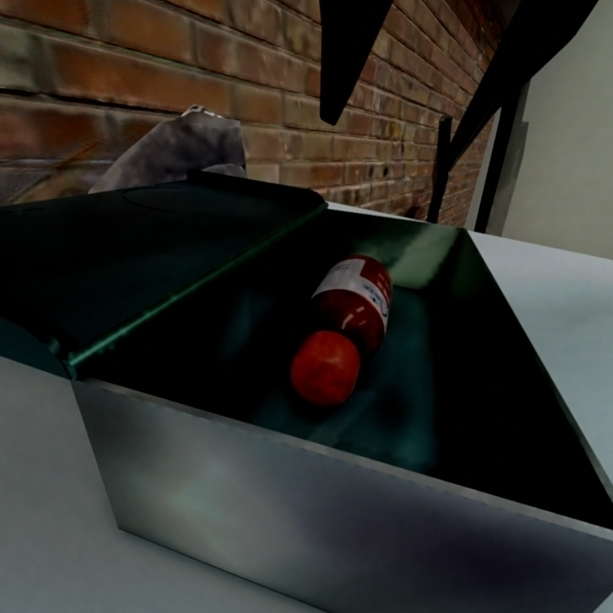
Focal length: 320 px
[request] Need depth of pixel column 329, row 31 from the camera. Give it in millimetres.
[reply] 128 millimeters
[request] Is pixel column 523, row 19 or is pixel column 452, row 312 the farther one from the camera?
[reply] pixel column 452, row 312
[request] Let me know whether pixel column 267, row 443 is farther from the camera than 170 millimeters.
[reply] no
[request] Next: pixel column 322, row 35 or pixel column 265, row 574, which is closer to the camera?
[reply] pixel column 265, row 574
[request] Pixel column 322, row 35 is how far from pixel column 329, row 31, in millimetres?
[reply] 3 millimeters
